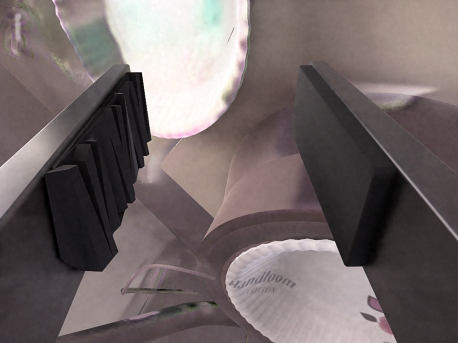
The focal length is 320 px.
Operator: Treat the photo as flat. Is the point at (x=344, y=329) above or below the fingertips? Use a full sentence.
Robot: The point at (x=344, y=329) appears below the fingertips in the photo.
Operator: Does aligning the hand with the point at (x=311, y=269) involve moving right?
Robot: yes
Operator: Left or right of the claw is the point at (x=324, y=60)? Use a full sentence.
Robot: With respect to the fingers, the point at (x=324, y=60) is located on the right.
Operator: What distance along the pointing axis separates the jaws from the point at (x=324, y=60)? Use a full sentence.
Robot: The point at (x=324, y=60) lies ahead of the gripper tips, along the gripper axis, by 4.0 in.
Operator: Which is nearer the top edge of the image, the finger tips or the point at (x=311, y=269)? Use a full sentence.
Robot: The finger tips are nearer the top of the image than the point at (x=311, y=269).
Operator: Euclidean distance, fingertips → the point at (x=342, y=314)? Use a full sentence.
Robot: Right now, the point at (x=342, y=314) is 8.8 in from the gripper tips.
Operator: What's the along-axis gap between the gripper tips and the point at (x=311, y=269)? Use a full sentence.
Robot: Measured along the approach axis, the fingertips are short of the point at (x=311, y=269) by 2.5 in.
